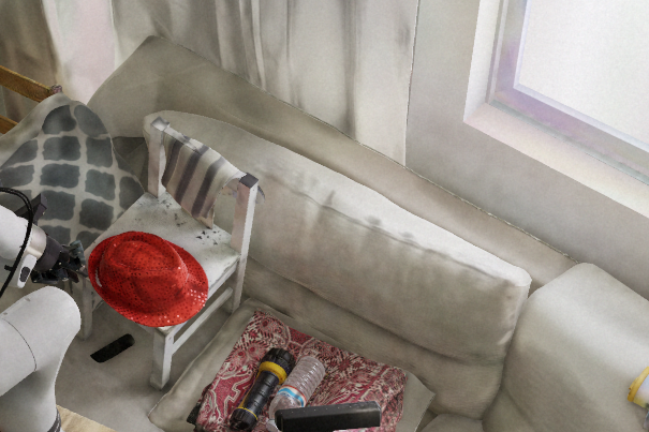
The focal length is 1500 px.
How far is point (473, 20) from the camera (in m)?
3.00
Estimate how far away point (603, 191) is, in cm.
301.5
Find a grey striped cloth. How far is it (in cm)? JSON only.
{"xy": [202, 190], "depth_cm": 309.8}
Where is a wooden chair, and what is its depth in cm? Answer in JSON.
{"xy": [25, 85], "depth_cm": 370.4}
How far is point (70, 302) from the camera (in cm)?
249.3
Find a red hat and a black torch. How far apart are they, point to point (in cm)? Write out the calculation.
Red hat: pixel (143, 266), depth ≈ 309.8 cm
Black torch: pixel (270, 366), depth ≈ 316.3 cm
Difference across the image ≈ 34.5 cm
Depth difference = 316.3 - 309.8 = 6.5 cm
Straight-line distance = sqrt(difference across the image^2 + depth difference^2) = sqrt(34.5^2 + 6.5^2) = 35.1 cm
